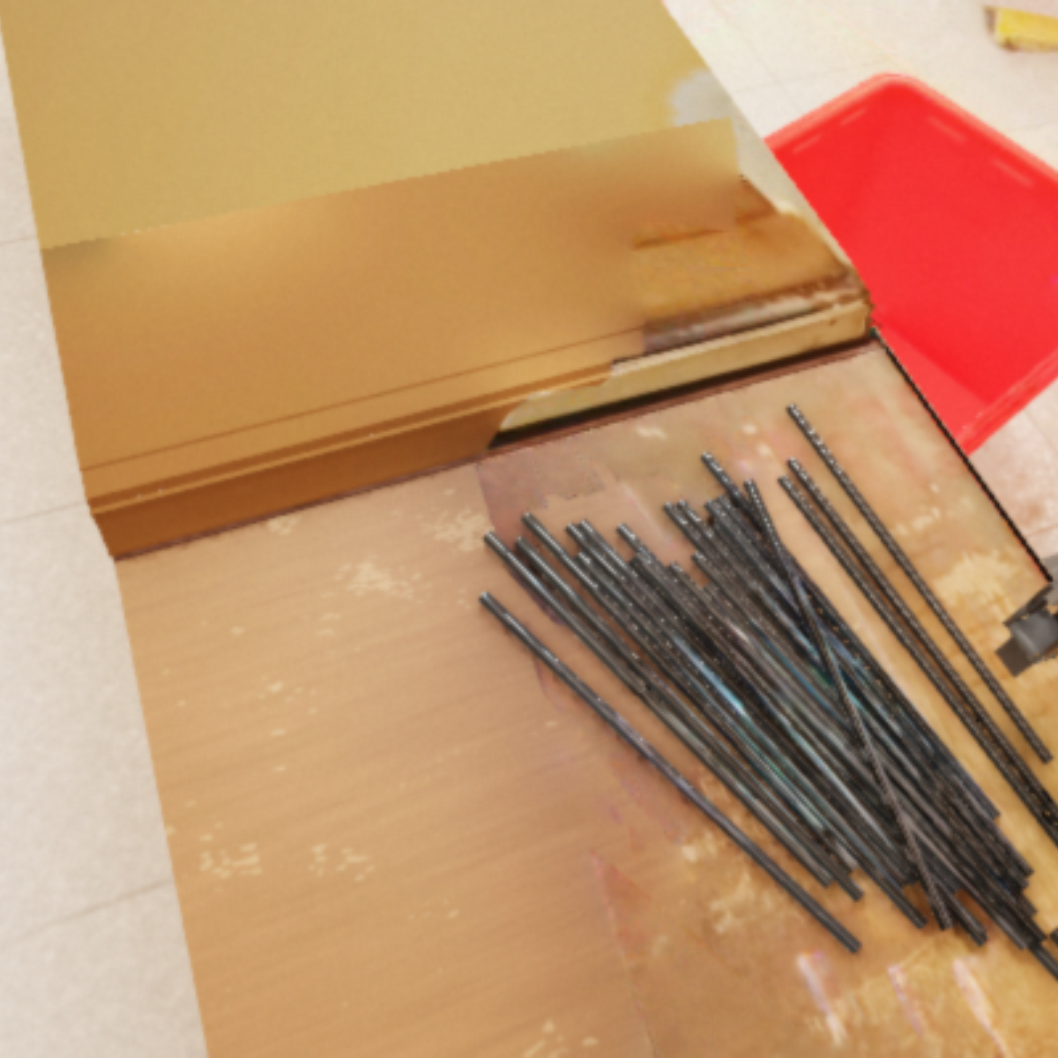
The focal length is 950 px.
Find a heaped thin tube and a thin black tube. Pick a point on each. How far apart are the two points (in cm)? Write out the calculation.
Heaped thin tube: at (927, 771), depth ≈ 67.8 cm
Thin black tube: at (831, 466), depth ≈ 81.9 cm
Offset in the image plane ≈ 22.8 cm
Depth offset = 81.9 − 67.8 = 14.1 cm
Total distance = √(offset in the image plane² + depth offset²) = √(22.8² + 14.1²) = 26.8 cm
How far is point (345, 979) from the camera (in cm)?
59.1
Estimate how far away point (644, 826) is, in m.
0.66
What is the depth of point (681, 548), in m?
0.77
